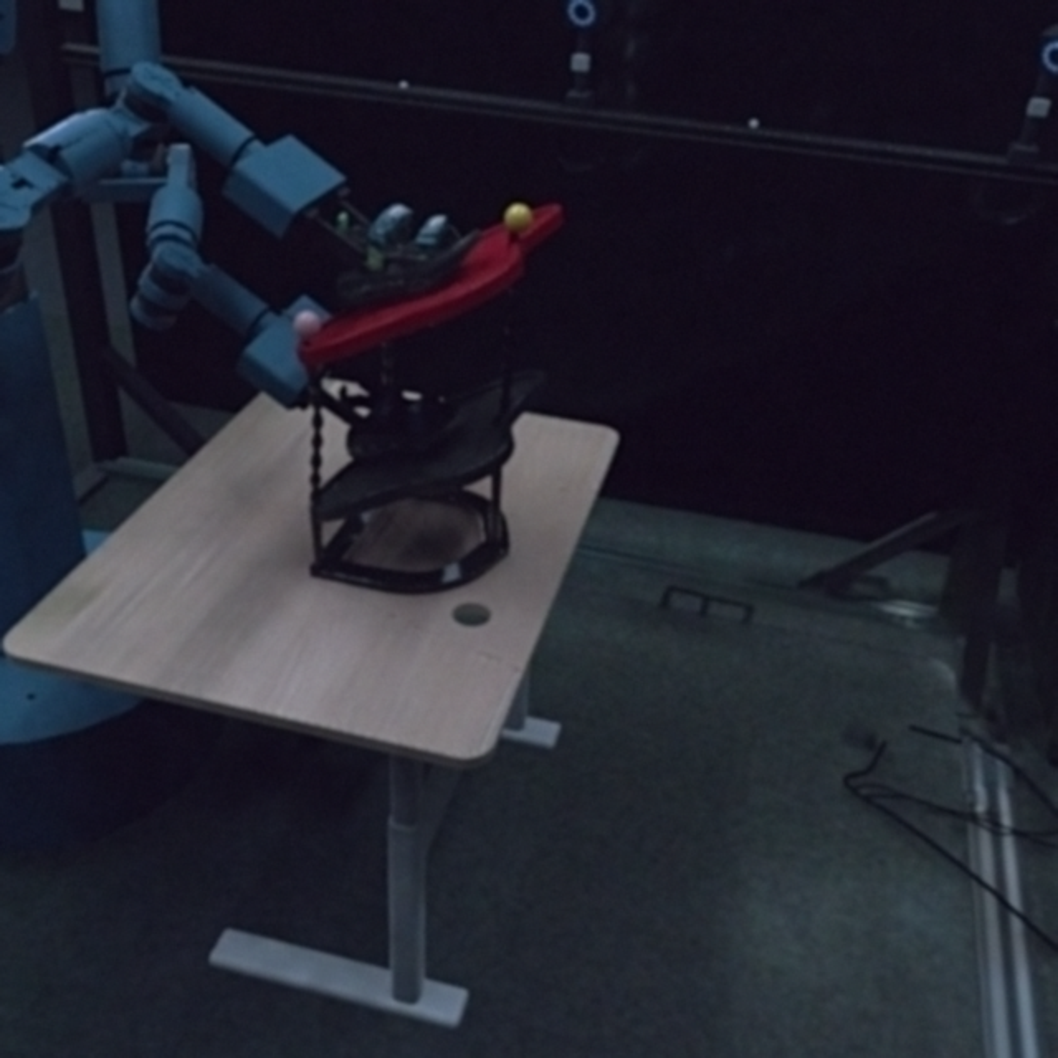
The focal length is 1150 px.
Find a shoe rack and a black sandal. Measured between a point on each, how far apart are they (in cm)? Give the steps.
Shoe rack: pixel (333, 343), depth ≈ 127.9 cm
Black sandal: pixel (410, 271), depth ≈ 130.2 cm
Offset across the image ≈ 11.9 cm
Depth offset = 130.2 − 127.9 = 2.3 cm
Distance = √(offset across the image² + depth offset²) = √(11.9² + 2.3²) = 12.1 cm
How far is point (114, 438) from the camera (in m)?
2.78
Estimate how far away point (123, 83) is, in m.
1.61
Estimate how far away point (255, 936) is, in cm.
170.3
